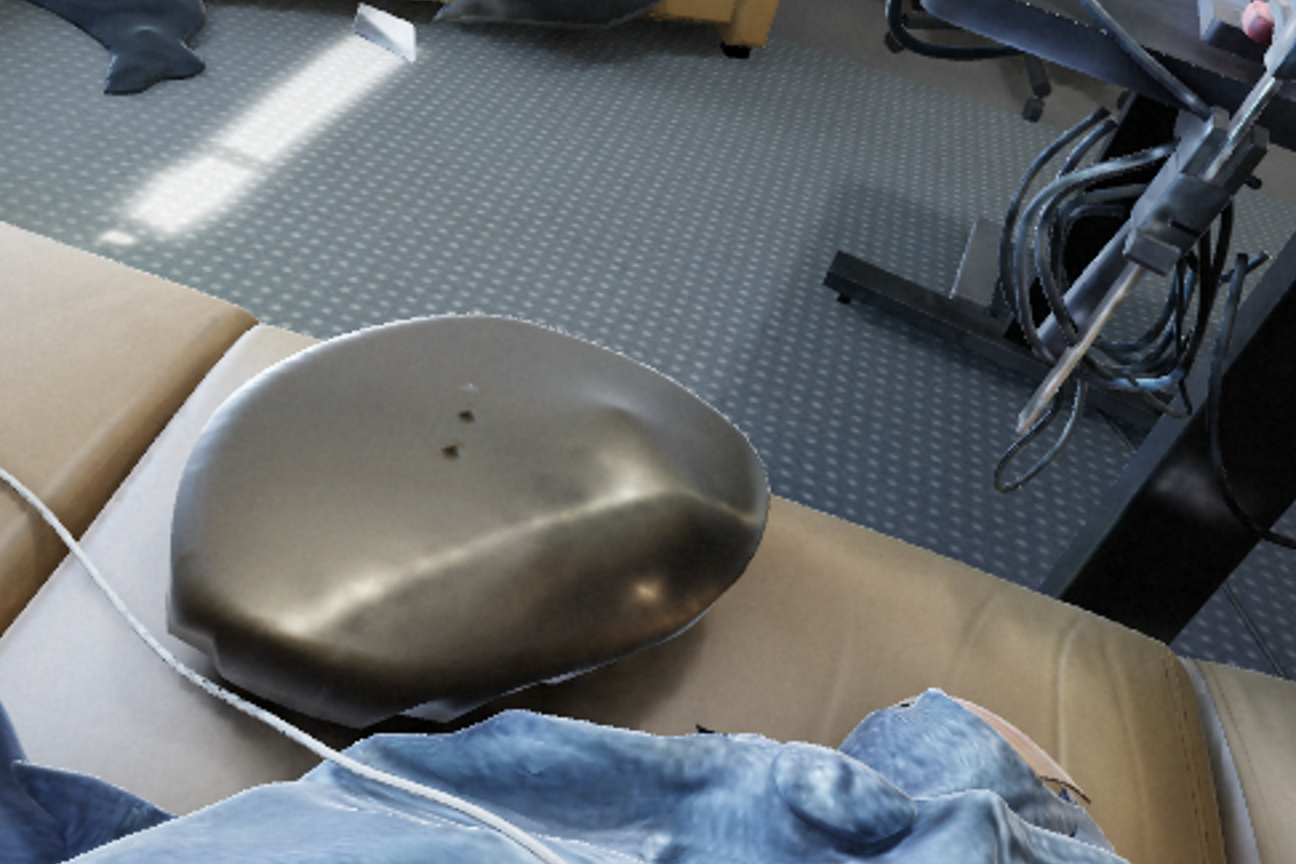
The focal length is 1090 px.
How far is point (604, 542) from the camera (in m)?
0.436
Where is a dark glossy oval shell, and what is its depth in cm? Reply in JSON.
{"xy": [361, 537], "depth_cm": 43.7}
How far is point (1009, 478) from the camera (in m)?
1.425
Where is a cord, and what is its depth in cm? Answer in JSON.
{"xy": [1166, 78], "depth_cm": 51.5}
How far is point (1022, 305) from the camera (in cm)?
58.4
